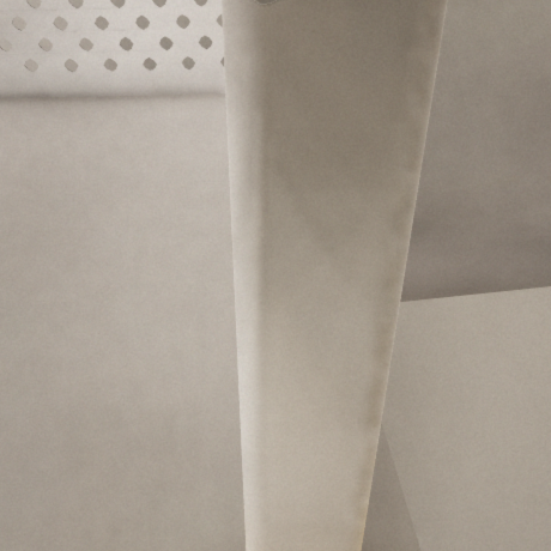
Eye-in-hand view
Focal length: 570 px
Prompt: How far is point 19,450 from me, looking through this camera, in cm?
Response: The camera is 14.5 centimeters from point 19,450.

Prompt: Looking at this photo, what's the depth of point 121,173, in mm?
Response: 284 millimeters.

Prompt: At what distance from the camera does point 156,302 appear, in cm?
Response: 19.7 centimeters.

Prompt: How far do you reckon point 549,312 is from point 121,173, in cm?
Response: Looks like 42.0 centimeters.

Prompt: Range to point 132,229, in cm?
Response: 23.8 centimeters from the camera.

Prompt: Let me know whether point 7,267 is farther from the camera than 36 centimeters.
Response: no

